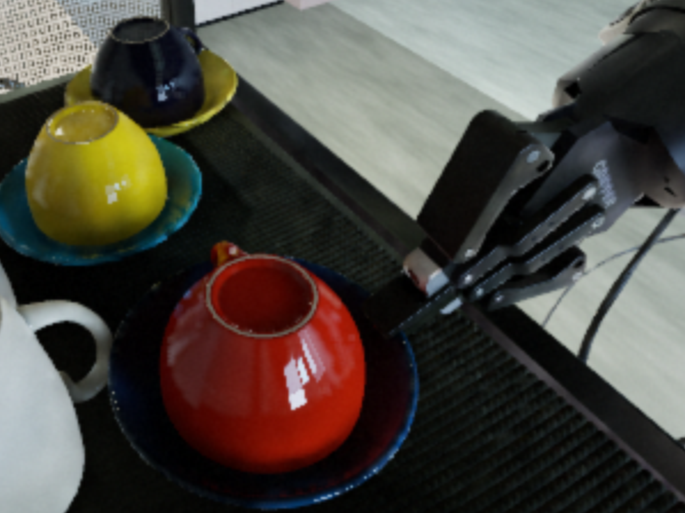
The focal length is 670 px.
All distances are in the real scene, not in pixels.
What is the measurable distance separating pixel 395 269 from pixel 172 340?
0.169 meters

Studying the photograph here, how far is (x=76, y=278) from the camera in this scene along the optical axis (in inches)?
15.06

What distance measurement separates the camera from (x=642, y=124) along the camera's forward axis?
0.299 m

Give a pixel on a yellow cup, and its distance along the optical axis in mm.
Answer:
[120,177], 375 mm

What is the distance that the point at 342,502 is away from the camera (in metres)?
0.302

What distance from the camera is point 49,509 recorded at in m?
0.261

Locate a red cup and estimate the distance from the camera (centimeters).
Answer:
[253,362], 25.7 centimeters

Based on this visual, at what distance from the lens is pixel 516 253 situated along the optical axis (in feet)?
1.050

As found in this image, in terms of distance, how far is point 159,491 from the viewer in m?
0.294

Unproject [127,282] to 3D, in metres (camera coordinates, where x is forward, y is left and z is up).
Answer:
(0.384, 0.130, -0.016)

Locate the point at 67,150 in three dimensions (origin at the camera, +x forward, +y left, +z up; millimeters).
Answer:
(361, 160, 62)

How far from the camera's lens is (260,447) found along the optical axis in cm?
27.0

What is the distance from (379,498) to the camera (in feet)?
1.004
